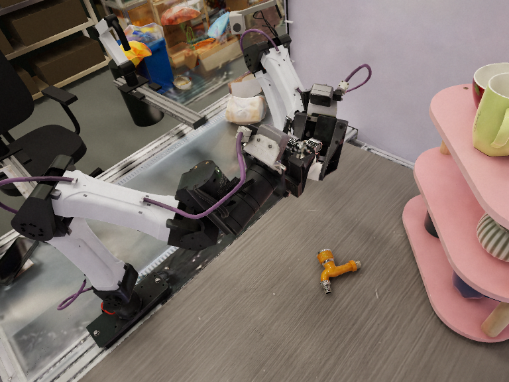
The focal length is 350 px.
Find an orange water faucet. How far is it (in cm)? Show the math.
Position in the image: (325, 257)
Edge pixels: (319, 250), (339, 274)
Size in pixels = √((339 - 319)² + (274 - 250)²) = 31 px
Actual size ≈ 7.3 cm
Depth = focal length × actual size / size in pixels = 350 × 7.3 / 31 = 82.4 cm
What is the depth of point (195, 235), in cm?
53.3
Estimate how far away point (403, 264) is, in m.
0.858
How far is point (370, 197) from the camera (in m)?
1.018
